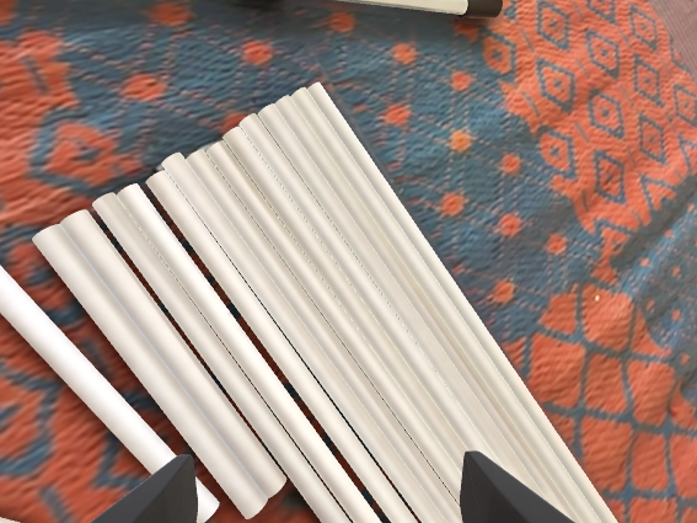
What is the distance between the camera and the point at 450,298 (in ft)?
1.150

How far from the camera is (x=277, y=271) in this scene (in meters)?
0.295

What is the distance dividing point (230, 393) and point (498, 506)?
21.0 cm

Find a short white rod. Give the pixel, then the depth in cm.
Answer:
[65,356], 23.5 cm

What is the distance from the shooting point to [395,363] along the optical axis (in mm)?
316

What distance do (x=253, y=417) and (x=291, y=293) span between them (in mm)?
72

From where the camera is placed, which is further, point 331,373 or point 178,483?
point 331,373

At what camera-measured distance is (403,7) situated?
0.397 m

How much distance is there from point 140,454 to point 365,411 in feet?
0.410

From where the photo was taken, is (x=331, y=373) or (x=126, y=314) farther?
(x=331, y=373)

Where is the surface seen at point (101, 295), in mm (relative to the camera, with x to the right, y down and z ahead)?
(-122, 17, 248)

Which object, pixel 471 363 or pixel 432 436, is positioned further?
pixel 471 363

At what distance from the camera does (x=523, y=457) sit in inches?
13.66

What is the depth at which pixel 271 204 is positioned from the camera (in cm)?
30.9

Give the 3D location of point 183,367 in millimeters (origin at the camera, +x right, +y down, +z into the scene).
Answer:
(-84, 54, 258)

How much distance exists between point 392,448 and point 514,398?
103mm

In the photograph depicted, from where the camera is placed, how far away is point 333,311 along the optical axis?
0.305 metres

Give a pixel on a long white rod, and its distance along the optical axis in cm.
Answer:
(315, 457), 28.0 cm

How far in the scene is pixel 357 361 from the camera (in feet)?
1.019
